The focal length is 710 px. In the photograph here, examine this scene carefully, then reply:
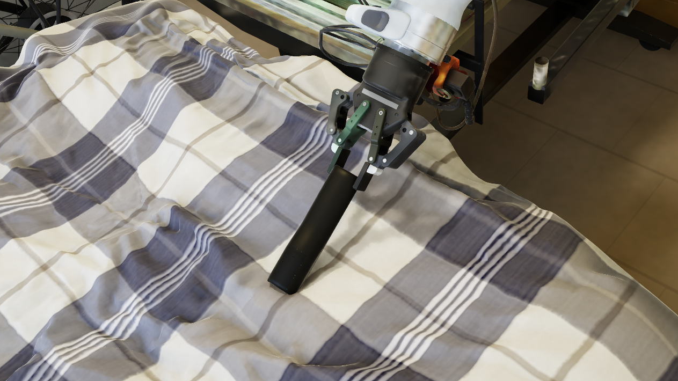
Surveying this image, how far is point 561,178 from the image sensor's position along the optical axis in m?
1.87

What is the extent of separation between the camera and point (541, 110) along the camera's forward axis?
204.2cm

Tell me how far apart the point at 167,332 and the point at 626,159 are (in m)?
1.41

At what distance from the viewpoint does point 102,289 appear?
954 mm

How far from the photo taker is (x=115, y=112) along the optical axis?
1231 mm

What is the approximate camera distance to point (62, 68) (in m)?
1.28

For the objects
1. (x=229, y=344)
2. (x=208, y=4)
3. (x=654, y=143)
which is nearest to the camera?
(x=229, y=344)

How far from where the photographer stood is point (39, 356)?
893 mm

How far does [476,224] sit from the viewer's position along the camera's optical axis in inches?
36.43

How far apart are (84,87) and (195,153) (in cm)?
30.7

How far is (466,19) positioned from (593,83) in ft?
3.51

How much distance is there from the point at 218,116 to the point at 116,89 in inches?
8.98

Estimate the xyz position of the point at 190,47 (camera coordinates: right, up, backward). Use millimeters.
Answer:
(-268, 258, -1284)

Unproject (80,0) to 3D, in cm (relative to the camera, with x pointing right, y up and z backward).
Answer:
(-91.5, 67.4, -251.9)

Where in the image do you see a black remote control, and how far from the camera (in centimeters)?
(333, 207), 88.7 centimeters

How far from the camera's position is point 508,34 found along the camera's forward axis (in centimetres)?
229.3

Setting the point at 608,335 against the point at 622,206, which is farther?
the point at 622,206

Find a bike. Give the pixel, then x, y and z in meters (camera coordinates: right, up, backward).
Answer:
(25, 27), at (-0.892, 0.463, -2.022)

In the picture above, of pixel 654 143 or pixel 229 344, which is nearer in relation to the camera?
pixel 229 344
